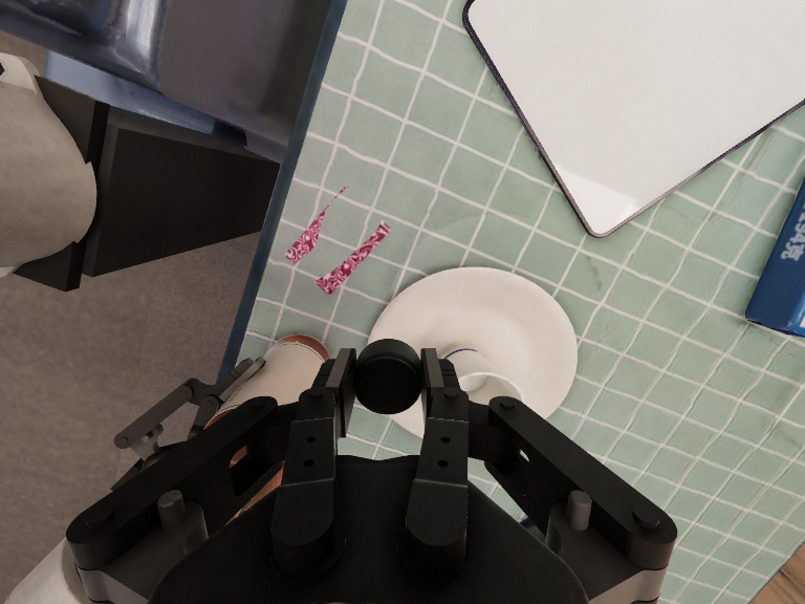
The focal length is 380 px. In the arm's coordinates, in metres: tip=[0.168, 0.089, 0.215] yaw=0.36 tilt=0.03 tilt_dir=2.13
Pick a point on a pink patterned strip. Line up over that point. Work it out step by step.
Pink patterned strip: at (367, 249)
Spot straight below the gripper: (396, 279)
Gap right in the picture ≈ -0.026 m
Gap up in the picture ≈ 0.029 m
Picture right, in the arm's axes = (cos(yaw), sin(yaw)) = (cos(0.36), sin(0.36)) = (0.936, 0.352)
Picture up, in the arm's axes = (-sin(yaw), cos(yaw)) = (-0.352, 0.936)
Move = gap right × picture right + gap up × picture up = -0.026 × (0.936, 0.352) + 0.029 × (-0.352, 0.936) = (-0.035, 0.018) m
New position = tip + move = (0.168, 0.089) + (-0.035, 0.018) = (0.133, 0.107) m
Length of the move = √((-0.035)² + 0.018²) = 0.039 m
Lined up to begin with (within 0.02 m)? 0.039 ≥ 0.02, so no
